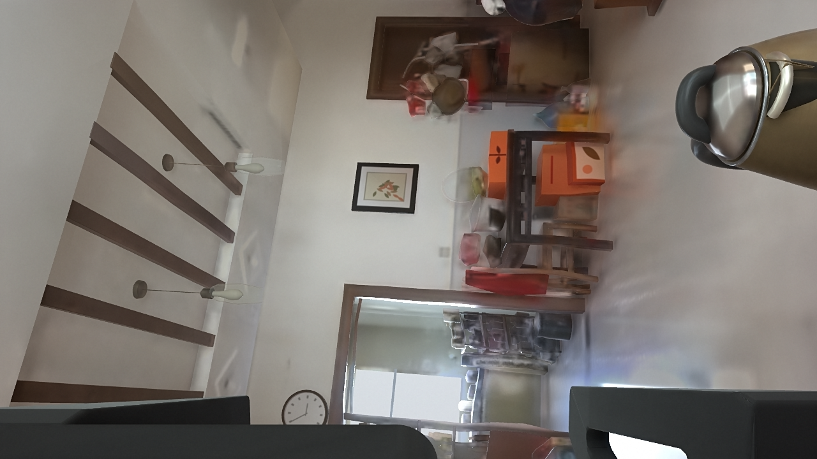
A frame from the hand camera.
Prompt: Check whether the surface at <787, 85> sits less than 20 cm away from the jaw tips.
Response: no

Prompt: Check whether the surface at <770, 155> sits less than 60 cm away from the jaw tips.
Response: yes

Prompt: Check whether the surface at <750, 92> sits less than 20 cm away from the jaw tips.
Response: no

